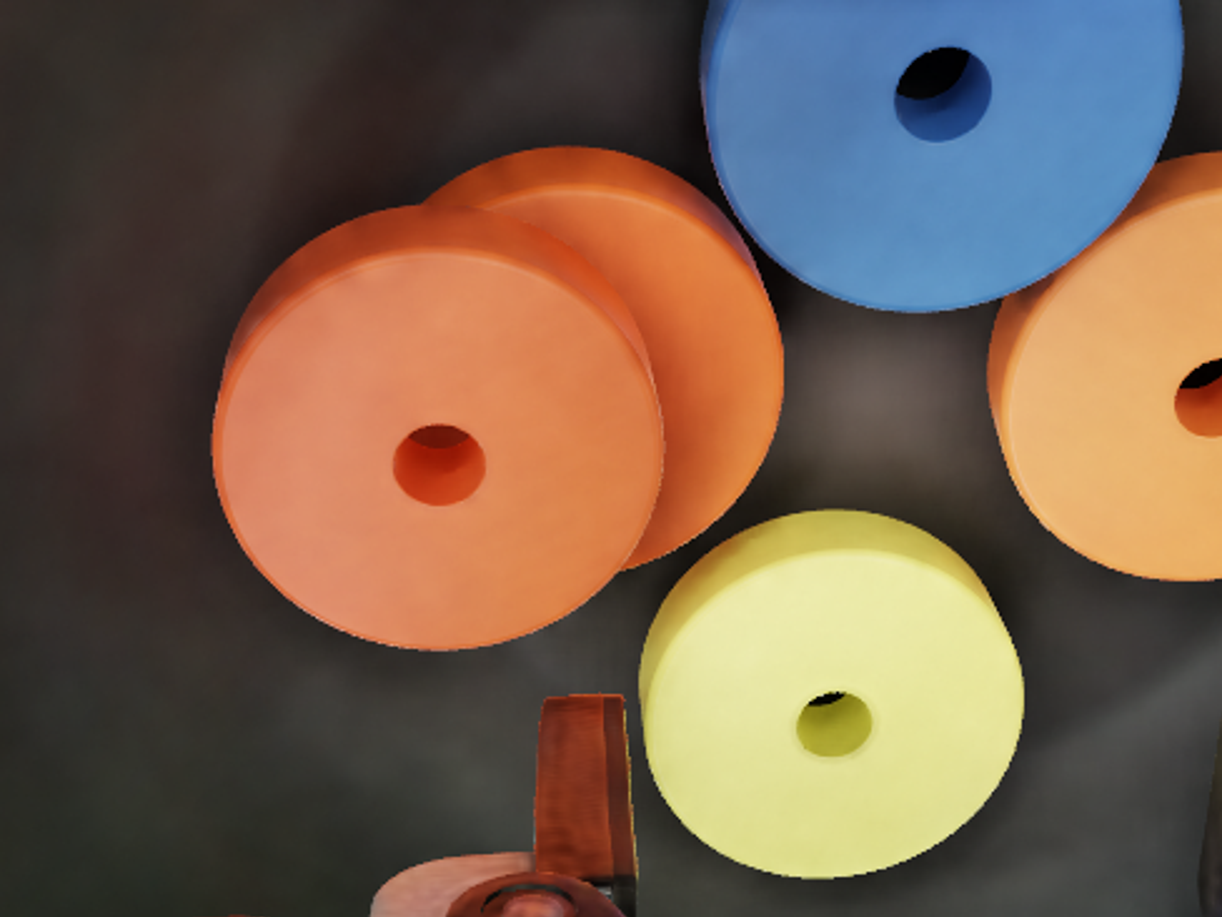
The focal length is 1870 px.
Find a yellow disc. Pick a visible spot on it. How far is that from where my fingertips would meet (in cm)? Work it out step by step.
Where the fingertips would meet: pixel (905, 782), depth: about 17.1 cm
Yellow disc: pixel (860, 595), depth: about 16.9 cm
Forward = object depth - fingertip depth = 16.9 - 17.1 = -0.2 cm
Right of the fingertips: about -0.4 cm
Down from the fingertips: about -1.7 cm
Straight-line distance = sqrt(forward^2 + right^2 + down^2) = sqrt((-0.2)^2 + (-0.4)^2 + (-1.7)^2) = 1.8 cm
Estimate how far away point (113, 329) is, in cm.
15.2
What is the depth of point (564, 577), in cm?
15.6
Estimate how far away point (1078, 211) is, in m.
0.148
